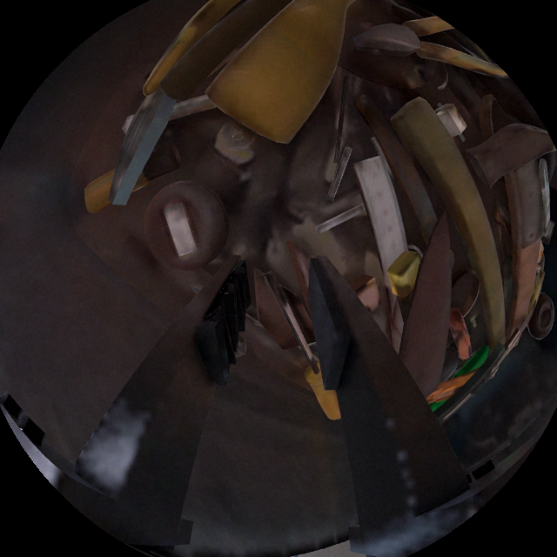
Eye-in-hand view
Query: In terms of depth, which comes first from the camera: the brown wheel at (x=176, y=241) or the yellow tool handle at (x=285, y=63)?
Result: The yellow tool handle
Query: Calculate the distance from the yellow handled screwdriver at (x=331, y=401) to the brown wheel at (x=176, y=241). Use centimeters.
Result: 14.5 centimeters
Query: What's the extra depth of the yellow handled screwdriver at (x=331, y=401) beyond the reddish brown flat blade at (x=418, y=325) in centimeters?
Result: 3.3 centimeters
